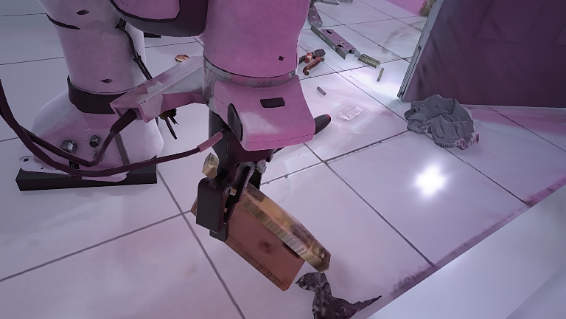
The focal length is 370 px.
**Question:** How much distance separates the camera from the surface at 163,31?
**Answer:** 30.3 centimetres

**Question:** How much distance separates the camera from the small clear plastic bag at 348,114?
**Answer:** 88.4 centimetres

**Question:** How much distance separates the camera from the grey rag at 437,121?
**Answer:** 83.9 centimetres

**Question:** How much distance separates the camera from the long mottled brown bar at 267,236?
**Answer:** 47.1 centimetres

